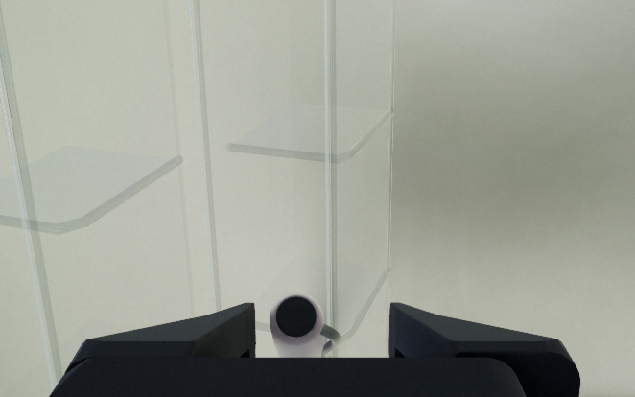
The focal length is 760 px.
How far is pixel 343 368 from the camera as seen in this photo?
0.383 feet

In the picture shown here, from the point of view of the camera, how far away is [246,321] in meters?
0.178

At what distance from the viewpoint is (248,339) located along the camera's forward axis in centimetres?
18.2

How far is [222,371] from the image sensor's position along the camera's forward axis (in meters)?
0.116

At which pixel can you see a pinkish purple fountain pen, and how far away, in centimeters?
(289, 313), 18.1 centimeters

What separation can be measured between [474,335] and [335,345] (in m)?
0.068

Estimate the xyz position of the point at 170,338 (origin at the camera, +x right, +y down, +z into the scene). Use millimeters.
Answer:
(-24, 23, 127)

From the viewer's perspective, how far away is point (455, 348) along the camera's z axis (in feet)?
0.398

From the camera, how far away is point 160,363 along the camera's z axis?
4.63 inches

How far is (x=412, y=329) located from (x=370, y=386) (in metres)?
0.045

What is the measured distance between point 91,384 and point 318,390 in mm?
34

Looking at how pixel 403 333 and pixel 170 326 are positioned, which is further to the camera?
pixel 403 333

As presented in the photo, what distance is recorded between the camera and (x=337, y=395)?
0.113m

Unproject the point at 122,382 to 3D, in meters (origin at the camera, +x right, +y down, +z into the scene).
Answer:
(-0.029, 0.027, 0.115)

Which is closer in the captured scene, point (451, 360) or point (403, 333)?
point (451, 360)

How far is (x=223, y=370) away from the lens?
0.116 m

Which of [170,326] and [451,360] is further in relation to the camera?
[170,326]
